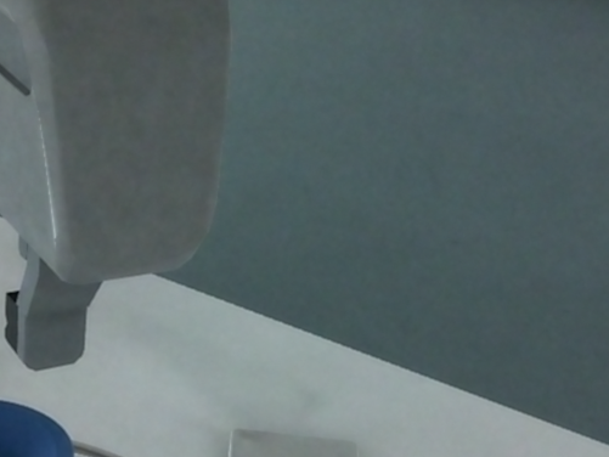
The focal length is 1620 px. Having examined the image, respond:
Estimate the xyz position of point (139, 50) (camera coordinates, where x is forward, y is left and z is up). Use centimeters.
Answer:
(36.0, 3.7, 4.0)

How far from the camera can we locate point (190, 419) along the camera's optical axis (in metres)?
0.792

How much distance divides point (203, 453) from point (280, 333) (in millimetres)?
132

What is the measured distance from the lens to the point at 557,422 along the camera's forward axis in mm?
2320

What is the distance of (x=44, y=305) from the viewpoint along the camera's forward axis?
0.421 meters

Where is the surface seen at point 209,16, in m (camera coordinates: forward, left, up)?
(0.369, 0.022, 0.048)

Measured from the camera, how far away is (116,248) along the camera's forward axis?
37.1 centimetres

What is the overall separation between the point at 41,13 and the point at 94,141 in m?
0.030

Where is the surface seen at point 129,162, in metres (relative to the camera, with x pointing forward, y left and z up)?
(0.365, 0.040, 0.015)

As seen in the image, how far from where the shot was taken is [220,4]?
0.371 meters

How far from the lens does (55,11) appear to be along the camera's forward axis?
0.351 m

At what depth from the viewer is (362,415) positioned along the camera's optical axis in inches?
32.06

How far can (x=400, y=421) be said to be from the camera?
81.3cm

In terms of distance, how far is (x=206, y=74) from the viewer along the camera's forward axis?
37.0 cm
